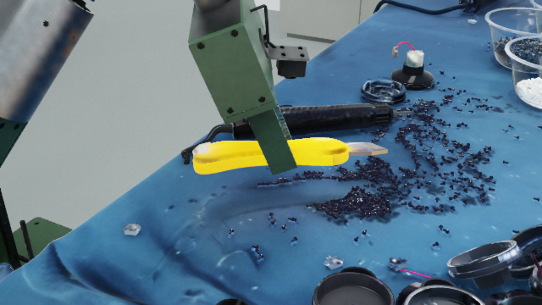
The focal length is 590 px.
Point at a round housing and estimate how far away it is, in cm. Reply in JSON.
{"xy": [491, 261], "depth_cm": 45.7}
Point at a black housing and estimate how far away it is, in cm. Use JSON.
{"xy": [417, 74], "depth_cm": 84.3}
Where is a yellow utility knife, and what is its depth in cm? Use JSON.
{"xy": [210, 161], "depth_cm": 53.9}
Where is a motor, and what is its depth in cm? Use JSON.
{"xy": [414, 55], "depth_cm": 83.3}
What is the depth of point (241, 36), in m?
0.416
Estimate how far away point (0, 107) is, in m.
0.380
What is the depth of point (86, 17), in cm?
39.2
